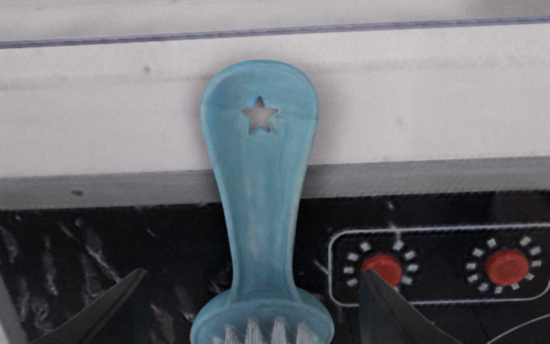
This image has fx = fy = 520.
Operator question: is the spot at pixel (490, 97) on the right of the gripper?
Yes.

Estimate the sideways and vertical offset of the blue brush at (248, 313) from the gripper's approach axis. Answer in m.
Left: 0.003 meters, down: 0.015 meters.

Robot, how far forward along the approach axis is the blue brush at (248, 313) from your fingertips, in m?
0.024 meters.

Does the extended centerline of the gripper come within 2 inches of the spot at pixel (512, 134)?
No.

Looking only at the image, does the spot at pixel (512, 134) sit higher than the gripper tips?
Yes.

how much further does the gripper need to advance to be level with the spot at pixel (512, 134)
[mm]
32 millimeters.

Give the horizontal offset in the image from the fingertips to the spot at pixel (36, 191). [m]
Left: 0.060 meters.

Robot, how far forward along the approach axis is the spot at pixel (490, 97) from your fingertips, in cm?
2.8 centimeters.

